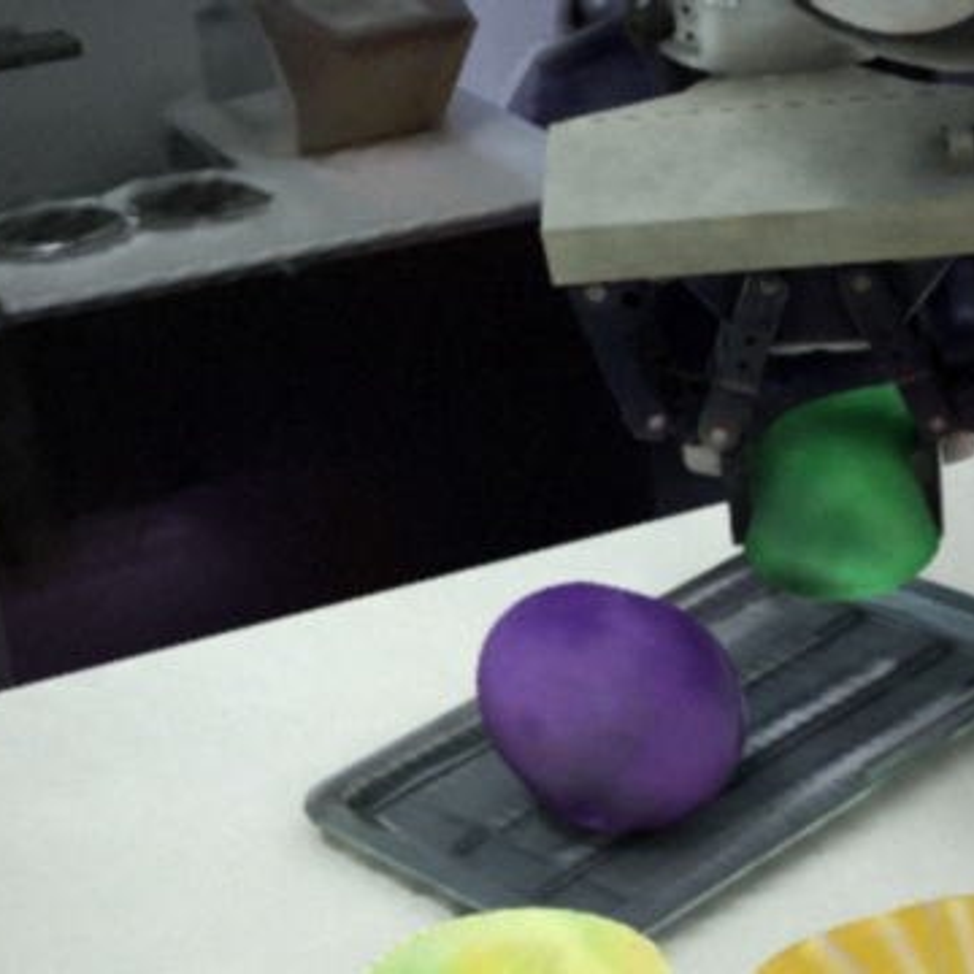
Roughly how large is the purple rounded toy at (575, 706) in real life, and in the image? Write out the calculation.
Physical span ≈ 8.0 cm
Edge pixels: (479, 706), (746, 706)
Span in pixels = 746 − 479 = 267 px
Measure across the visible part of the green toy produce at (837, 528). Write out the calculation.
Physical span ≈ 6.1 cm
Edge pixels: (807, 403), (855, 600)
Span in pixels = √((855 − 807)² + (600 − 403)²) = 203 px
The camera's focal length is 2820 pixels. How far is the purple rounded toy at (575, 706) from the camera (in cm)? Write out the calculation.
Distance = focal length × physical span ÷ span in pixels = 2820 × 8.0 ÷ 267 = 84.5 cm
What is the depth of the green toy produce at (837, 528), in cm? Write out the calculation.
Distance = focal length × physical span ÷ span in pixels = 2820 × 6.1 ÷ 203 = 84.7 cm
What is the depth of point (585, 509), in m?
2.748
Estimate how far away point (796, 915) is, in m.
0.804
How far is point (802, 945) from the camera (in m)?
0.579
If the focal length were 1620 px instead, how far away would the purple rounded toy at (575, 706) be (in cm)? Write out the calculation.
Distance = focal length × physical span ÷ span in pixels = 1620 × 8.0 ÷ 267 = 48.5 cm
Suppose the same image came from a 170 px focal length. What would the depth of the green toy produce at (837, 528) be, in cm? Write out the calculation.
Distance = focal length × physical span ÷ span in pixels = 170 × 6.1 ÷ 203 = 5.1 cm
